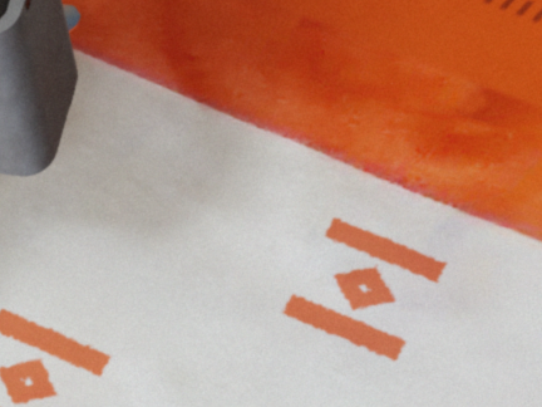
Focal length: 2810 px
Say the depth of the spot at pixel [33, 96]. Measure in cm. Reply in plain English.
Approximately 83.7 centimeters.
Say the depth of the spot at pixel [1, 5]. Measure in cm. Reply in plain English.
Approximately 80.5 centimeters.
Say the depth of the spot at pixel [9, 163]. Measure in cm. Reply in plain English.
Approximately 86.6 centimeters.
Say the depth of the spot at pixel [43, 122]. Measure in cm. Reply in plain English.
Approximately 85.3 centimeters.
